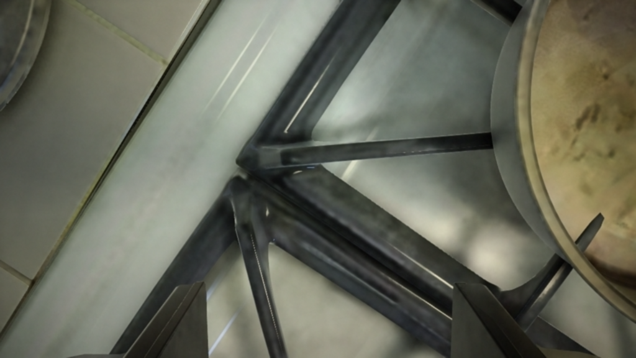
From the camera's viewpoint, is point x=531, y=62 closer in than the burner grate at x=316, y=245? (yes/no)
yes
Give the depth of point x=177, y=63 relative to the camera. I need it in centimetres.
~23.1 centimetres
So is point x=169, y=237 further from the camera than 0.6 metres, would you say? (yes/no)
no
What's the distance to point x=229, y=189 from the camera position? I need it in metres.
~0.226 metres
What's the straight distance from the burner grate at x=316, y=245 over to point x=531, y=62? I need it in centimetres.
~11.9 centimetres
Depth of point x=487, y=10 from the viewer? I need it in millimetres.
~206 millimetres
